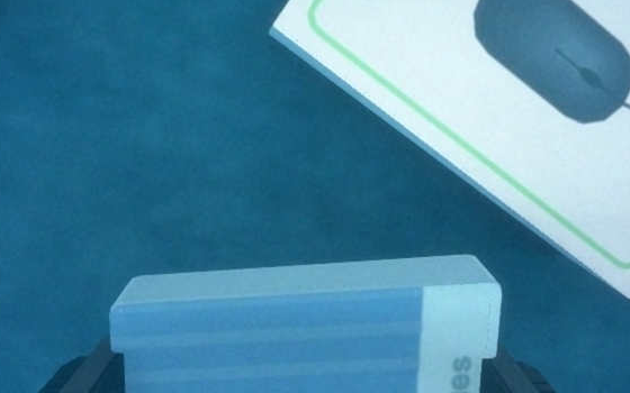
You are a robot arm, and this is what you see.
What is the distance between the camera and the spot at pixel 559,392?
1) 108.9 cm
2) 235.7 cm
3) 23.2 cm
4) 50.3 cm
3
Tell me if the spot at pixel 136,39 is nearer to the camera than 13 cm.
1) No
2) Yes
1
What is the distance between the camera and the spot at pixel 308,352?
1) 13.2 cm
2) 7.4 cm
1
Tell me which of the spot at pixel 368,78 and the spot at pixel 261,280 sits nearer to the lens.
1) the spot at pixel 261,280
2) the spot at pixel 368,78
1
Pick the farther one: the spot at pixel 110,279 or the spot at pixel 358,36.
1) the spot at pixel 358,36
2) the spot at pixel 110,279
2
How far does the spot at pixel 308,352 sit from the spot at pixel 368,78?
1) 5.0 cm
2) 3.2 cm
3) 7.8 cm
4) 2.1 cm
3
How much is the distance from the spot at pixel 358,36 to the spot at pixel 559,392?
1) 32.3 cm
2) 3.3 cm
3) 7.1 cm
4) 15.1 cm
4
